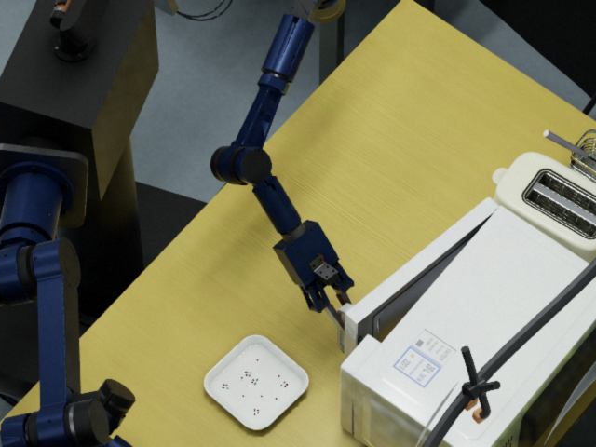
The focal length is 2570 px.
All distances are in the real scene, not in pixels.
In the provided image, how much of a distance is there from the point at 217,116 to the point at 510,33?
69.6cm

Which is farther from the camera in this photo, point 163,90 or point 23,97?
point 163,90

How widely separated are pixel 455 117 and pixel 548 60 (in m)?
0.941

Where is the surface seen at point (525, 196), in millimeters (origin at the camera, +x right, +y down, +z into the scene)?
(408, -49, 4616)

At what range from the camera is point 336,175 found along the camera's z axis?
482.6 cm

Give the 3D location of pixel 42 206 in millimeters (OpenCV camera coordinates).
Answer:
(-419, -28, 4218)

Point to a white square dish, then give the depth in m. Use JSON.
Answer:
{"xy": [238, 386], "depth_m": 4.608}

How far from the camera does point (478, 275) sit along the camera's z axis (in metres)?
4.434

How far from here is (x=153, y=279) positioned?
4.719 meters

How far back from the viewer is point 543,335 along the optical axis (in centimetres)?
437.6

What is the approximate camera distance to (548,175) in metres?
4.641

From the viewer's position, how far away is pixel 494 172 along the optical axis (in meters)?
4.681

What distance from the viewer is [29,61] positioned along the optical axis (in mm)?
4309

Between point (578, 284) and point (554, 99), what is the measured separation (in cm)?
171.9

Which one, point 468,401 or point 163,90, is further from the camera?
point 163,90

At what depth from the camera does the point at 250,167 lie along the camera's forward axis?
4360 mm

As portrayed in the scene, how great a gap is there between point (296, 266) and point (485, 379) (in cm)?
125.9

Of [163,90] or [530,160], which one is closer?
[530,160]
